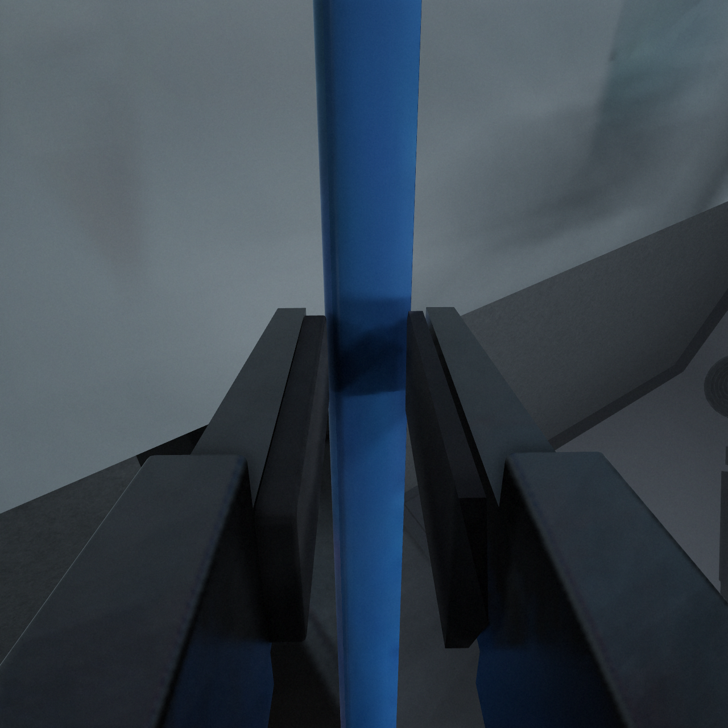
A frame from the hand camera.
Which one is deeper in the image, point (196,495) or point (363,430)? point (363,430)
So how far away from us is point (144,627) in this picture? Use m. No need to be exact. 0.02 m
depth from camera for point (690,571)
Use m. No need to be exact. 0.03 m
